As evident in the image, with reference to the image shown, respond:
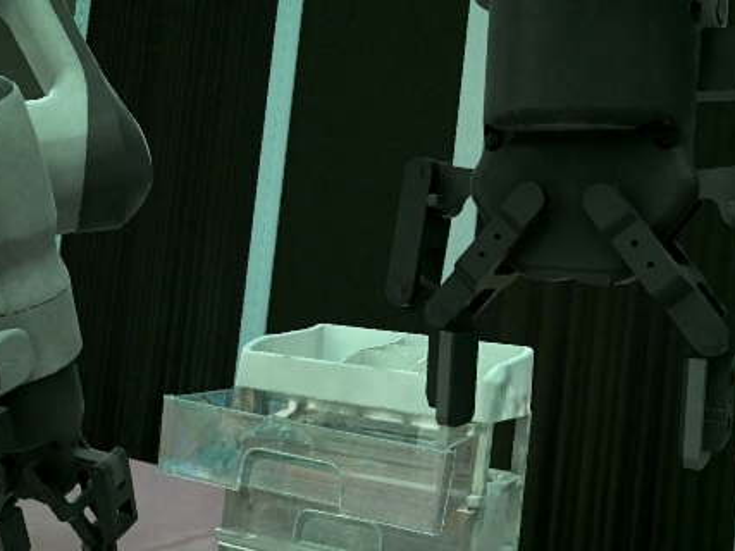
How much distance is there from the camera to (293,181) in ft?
5.64

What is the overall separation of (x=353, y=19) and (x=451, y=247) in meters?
0.51

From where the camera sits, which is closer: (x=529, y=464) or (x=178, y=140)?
(x=529, y=464)

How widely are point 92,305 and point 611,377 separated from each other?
0.99 m

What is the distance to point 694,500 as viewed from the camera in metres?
1.10

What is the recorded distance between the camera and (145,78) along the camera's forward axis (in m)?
1.73

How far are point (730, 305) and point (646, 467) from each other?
235mm

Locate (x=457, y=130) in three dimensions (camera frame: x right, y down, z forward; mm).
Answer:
(145, -235, 1446)

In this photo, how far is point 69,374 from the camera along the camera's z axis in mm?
575

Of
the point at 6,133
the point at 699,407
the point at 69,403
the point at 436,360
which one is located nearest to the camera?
the point at 699,407

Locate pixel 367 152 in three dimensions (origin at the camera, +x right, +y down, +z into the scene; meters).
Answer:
(0.000, -0.219, 1.591)

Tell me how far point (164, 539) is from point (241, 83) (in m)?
1.05

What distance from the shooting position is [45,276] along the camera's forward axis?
0.54 m

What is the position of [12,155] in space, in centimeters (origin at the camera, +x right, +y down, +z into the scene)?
(-20.1, -6.8, 50.8)

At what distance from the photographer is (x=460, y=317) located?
34.9 cm

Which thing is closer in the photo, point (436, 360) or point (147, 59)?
point (436, 360)

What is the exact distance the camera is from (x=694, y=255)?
114.0 centimetres

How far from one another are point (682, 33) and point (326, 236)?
1354 mm

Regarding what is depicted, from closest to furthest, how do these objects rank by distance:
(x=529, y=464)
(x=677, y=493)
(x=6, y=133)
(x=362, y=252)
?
(x=6, y=133) → (x=677, y=493) → (x=529, y=464) → (x=362, y=252)

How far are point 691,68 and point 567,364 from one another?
997 mm

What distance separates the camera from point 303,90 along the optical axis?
1726 millimetres

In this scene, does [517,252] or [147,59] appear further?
[147,59]

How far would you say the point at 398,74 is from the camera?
1558mm
